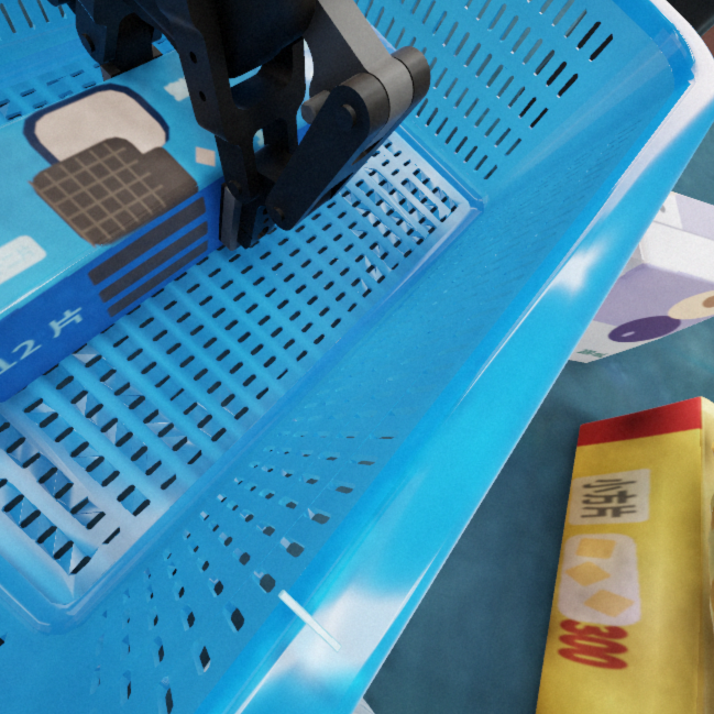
<question>Tell me the distance from the viewpoint to the spot at pixel (x=467, y=80). Measure in inches.</question>
<answer>8.9 inches.</answer>
<question>Quick sanity check: the blue basket at pixel (x=476, y=331) more than 6 inches out from the camera?</question>
<answer>No.</answer>
<question>Can you estimate how far the spot at pixel (x=217, y=14) is from the blue basket at pixel (x=476, y=331), in inches?</question>
<answer>3.8 inches.</answer>
<question>The spot at pixel (x=679, y=547) is how far from the camera, in inches?</question>
<answer>6.1 inches.</answer>
<question>The spot at pixel (x=221, y=489) from the spot at pixel (x=599, y=569), distance, in inches?</question>
<answer>6.2 inches.</answer>
<question>Could you estimate how far the spot at pixel (x=217, y=14) is from the camera, in inches?</question>
<answer>3.9 inches.</answer>
